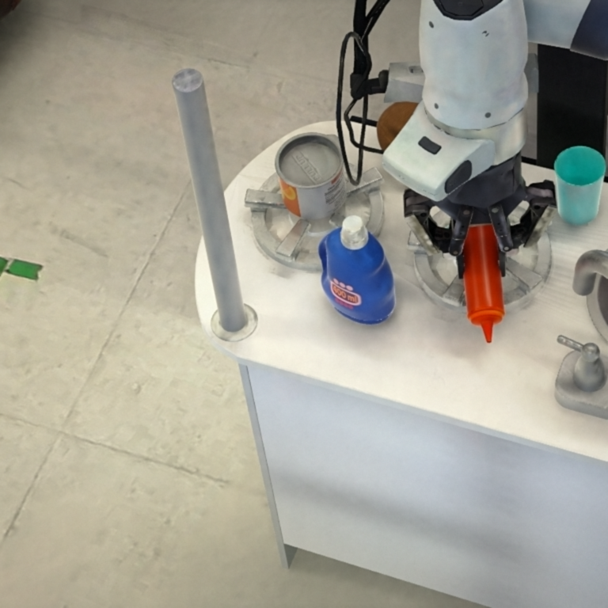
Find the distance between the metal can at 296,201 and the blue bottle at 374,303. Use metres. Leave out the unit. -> 0.14
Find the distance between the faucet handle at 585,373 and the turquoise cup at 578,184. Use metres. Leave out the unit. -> 0.23
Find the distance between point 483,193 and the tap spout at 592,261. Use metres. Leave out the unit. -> 0.11
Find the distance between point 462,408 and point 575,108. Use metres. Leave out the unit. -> 0.55
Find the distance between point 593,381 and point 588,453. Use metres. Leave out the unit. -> 0.06
